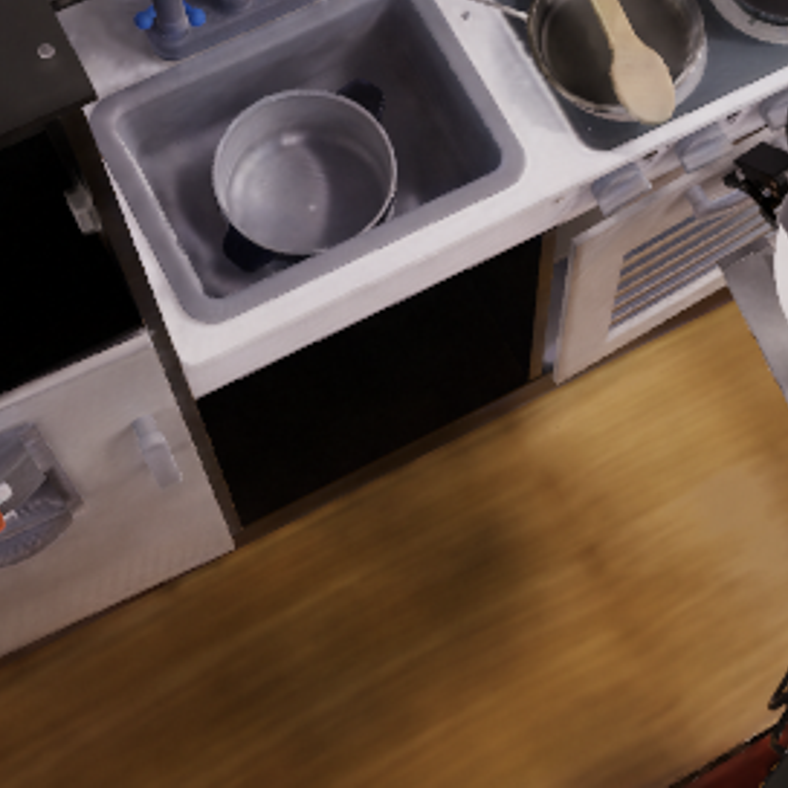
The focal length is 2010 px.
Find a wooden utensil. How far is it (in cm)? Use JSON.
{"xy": [641, 88], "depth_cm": 136.4}
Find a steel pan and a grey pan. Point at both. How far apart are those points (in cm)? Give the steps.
Steel pan: at (560, 42), depth ~ 140.8 cm
Grey pan: at (325, 189), depth ~ 143.0 cm
Difference in the image plane ~ 19.7 cm
Depth difference = 143.0 - 140.8 = 2.2 cm
Distance = sqrt(difference in the image plane**2 + depth difference**2) = sqrt(19.7**2 + 2.2**2) = 19.8 cm
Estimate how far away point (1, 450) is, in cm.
125.0
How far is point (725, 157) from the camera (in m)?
1.514
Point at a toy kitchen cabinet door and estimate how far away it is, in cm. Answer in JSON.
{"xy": [47, 534], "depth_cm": 141.0}
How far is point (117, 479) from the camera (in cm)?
142.1
